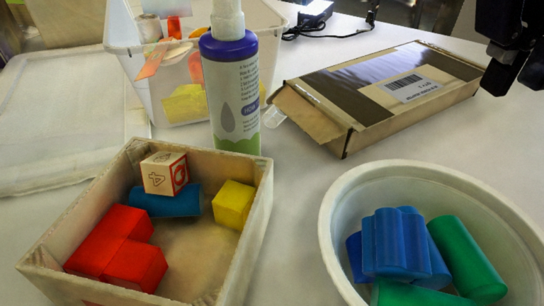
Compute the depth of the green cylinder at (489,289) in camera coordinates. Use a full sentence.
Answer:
The photo places the green cylinder at (489,289) at a depth of 201 mm.
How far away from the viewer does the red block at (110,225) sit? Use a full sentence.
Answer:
The scene depth at the red block at (110,225) is 243 mm.
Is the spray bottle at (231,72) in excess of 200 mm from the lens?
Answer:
yes
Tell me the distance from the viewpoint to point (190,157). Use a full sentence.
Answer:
From the lens, point (190,157) is about 277 mm away.
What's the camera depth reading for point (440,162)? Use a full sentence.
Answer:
The range from the camera to point (440,162) is 349 mm.
